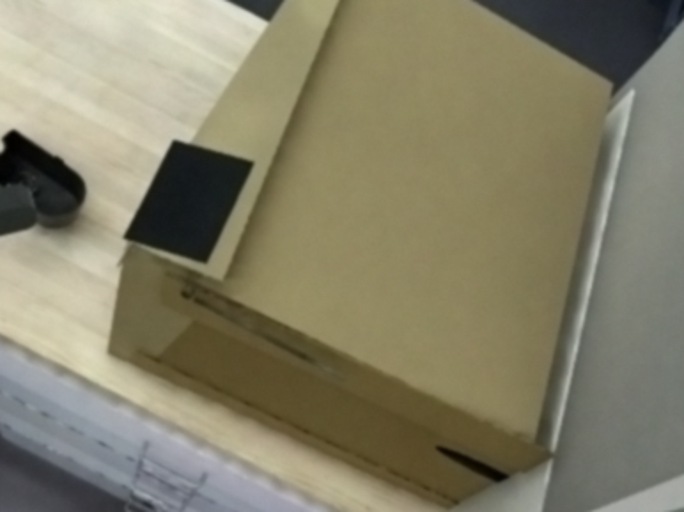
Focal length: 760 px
The image puts the brown cardboard box near column 403, row 176 at a depth of 1.08 meters.
The width of the brown cardboard box near column 403, row 176 is about 0.56 meters.
The drawer near column 29, row 442 and the black bin near column 68, row 190 differ in depth, and the closer of them is the black bin.
